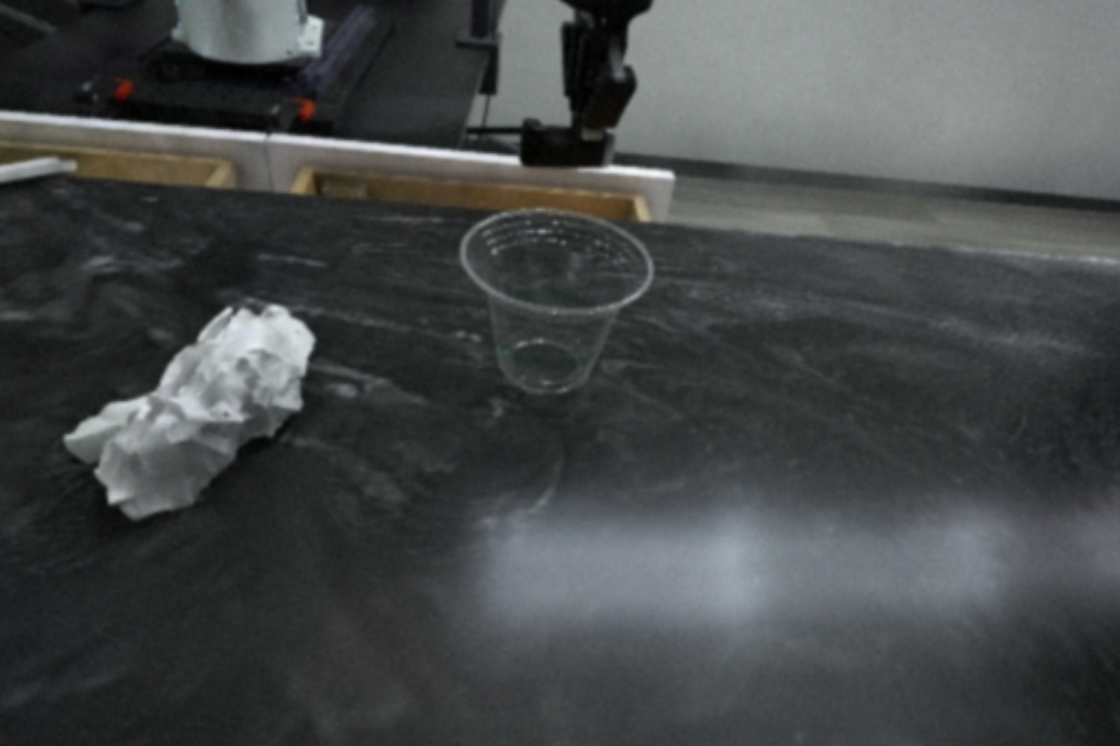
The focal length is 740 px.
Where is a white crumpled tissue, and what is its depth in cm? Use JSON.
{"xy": [244, 356], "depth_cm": 33.9}
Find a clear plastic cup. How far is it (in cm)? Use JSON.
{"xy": [530, 297], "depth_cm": 43.7}
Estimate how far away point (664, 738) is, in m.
0.280
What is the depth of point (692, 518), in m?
0.362
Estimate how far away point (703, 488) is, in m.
0.378
